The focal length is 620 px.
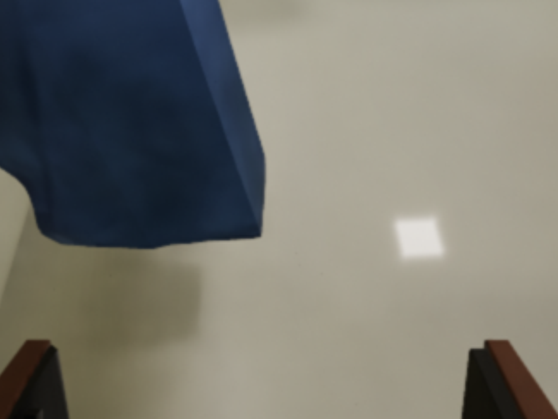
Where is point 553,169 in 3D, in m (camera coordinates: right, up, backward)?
(0.218, 0.033, -0.492)

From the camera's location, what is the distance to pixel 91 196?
10.82 inches

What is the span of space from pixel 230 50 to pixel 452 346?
0.774 feet

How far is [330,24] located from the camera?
61.9 centimetres

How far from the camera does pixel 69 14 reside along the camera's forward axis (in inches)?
8.09

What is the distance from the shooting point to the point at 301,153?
0.50 m

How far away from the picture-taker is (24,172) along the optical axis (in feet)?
0.87

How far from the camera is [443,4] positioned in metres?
0.64

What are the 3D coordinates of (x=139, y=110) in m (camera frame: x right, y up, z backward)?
(-0.054, 0.039, -0.241)

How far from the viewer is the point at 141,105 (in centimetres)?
23.9

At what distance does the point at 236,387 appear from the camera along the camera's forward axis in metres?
0.38

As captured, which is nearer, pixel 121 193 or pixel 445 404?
pixel 121 193

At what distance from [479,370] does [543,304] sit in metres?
0.34

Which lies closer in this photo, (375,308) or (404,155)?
(375,308)

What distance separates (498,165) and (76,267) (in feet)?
1.08

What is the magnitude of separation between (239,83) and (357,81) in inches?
11.41

